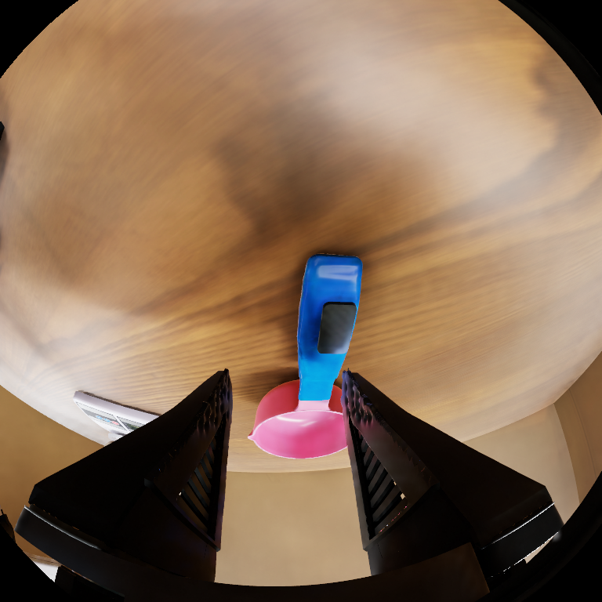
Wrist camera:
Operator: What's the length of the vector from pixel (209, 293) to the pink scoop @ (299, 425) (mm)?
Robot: Approximately 141 mm.
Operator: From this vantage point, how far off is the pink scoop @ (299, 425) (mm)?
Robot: Roughly 197 mm from the viewpoint.
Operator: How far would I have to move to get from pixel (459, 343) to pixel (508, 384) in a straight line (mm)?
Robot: Best guess: 156 mm.
